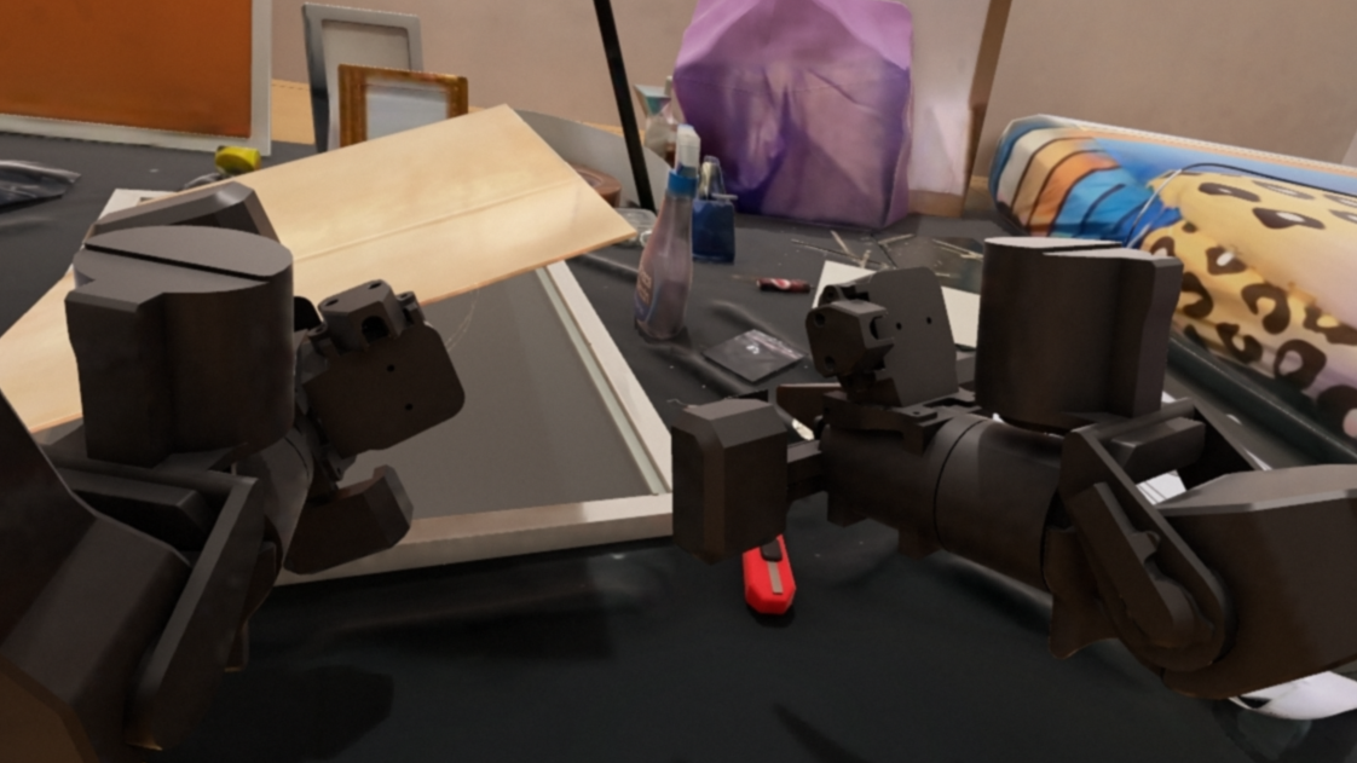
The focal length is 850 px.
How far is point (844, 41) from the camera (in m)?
1.236
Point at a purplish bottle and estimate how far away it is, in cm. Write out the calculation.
Position in the image: (653, 299)
Edge pixels: (654, 338), (677, 198)
Apparent size = sqrt((677 - 654)^2 + (338 - 198)^2) = 142 px
Actual size ≈ 14.2 cm
Distance = focal length * actual size / apparent size = 850 * 14.2 / 142 = 85.0 cm
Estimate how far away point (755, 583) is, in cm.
53.8
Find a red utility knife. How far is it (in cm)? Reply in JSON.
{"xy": [769, 587], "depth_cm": 53.8}
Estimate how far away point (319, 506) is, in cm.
40.1
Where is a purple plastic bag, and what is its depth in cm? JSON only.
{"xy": [813, 65], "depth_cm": 123.0}
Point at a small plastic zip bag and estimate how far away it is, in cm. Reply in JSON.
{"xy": [754, 350], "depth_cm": 87.9}
